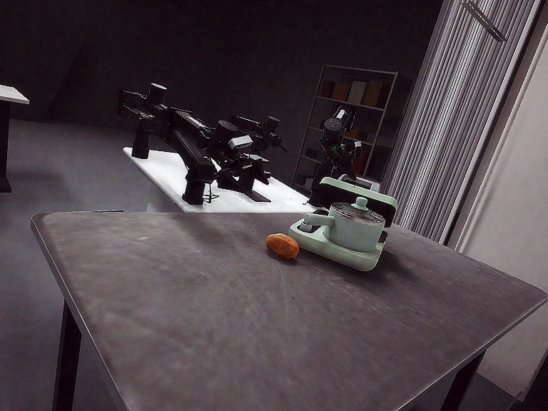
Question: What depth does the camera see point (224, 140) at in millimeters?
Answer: 1042 mm

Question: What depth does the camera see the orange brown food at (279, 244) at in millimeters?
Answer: 942 mm

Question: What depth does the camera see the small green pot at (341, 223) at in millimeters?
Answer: 973 mm

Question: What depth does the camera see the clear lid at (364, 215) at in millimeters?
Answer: 970 mm

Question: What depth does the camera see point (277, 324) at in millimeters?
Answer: 651 mm

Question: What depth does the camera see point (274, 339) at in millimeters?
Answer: 607 mm

